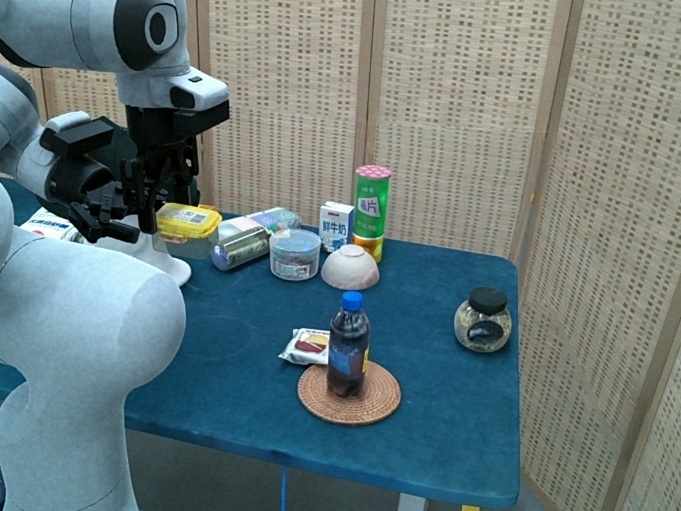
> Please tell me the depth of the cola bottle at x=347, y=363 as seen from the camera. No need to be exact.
0.9m.
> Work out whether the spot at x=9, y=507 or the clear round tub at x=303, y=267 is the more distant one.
The clear round tub at x=303, y=267.
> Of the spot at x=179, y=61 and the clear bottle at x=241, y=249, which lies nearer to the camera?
The spot at x=179, y=61.
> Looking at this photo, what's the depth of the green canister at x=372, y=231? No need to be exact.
1.3m.
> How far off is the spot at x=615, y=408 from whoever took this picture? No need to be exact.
1.4m.
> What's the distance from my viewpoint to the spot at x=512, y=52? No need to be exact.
1.4m.
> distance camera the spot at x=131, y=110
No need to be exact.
0.8m.
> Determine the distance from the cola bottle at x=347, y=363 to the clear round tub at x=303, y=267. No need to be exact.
0.4m.
